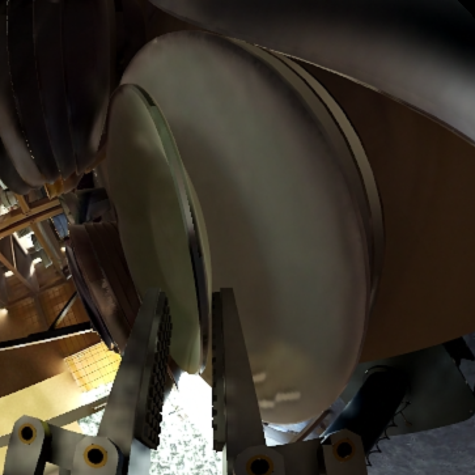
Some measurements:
1. The bowl at [102, 292] on the left side of the tool? Write 1 for yes and 0 for no.
1
2. Forward gap along the gripper's axis between gripper tips and the bowl at [102, 292] in cm? Reply in plain English.
About 9.8 centimeters.
